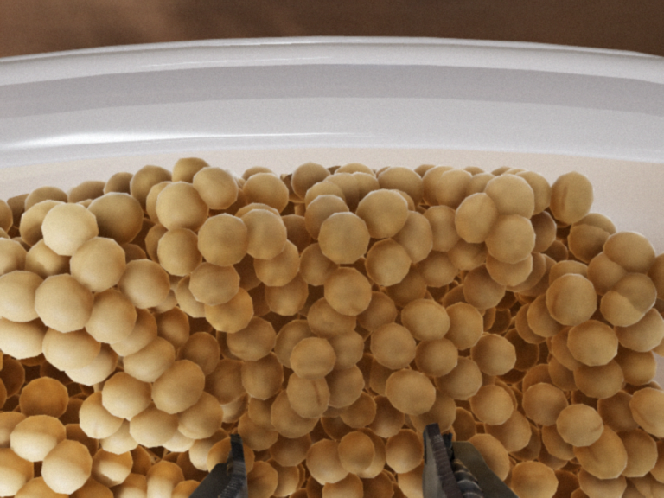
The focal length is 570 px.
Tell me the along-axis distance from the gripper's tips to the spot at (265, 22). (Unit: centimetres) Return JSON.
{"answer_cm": 5.5}

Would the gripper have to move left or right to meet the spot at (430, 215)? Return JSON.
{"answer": "right"}

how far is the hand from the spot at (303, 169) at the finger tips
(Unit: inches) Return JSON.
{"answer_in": 2.0}

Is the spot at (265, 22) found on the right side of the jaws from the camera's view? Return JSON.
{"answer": false}

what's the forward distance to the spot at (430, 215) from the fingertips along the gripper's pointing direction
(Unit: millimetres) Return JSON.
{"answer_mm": 8}

